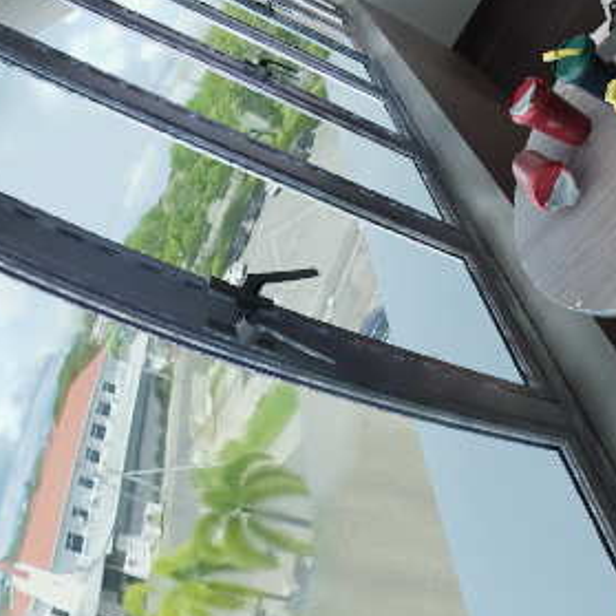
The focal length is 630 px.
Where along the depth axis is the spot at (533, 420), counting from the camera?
0.87 metres
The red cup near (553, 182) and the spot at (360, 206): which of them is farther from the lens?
The spot at (360, 206)
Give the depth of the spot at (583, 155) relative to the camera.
0.97 metres
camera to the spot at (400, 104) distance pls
2.16 metres
